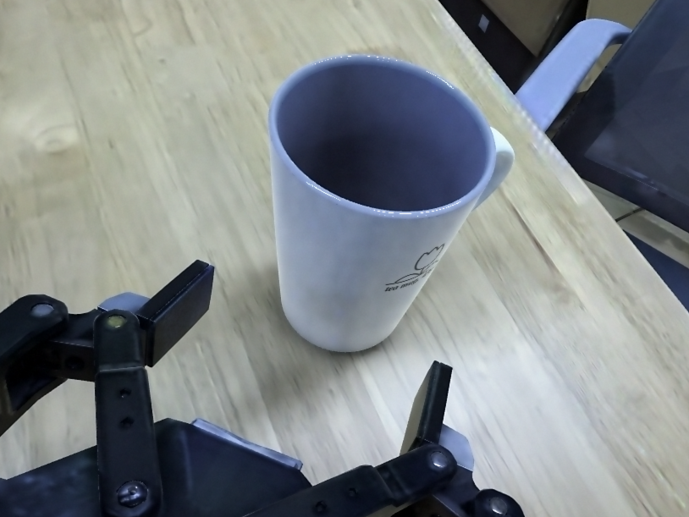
- pixel column 132, row 310 camera distance (centimeters): 16.4
- pixel column 677, row 14 compared to the white mug located at column 337, row 149, nearer: white mug located at column 337, row 149
- depth to pixel column 201, row 8 (centimeters): 42.9
- distance from camera to pixel column 593, row 356 (centimeters): 29.4
- camera depth of pixel column 62, row 33 (centimeters): 38.9
